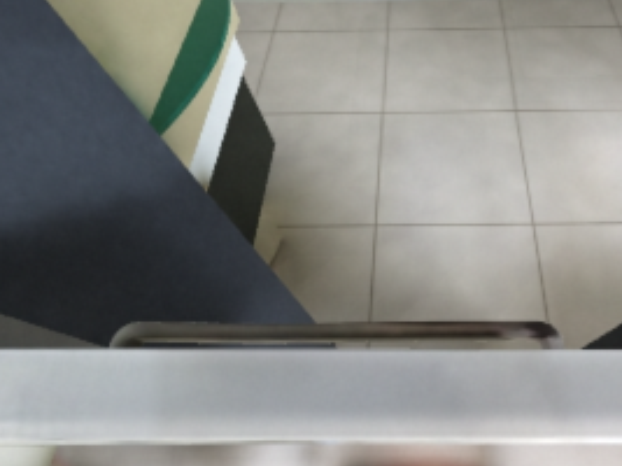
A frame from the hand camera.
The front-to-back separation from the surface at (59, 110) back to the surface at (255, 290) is 18.6 centimetres.
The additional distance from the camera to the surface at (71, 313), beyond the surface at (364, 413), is 16.4 centimetres.
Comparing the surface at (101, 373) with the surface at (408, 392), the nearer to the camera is the surface at (408, 392).
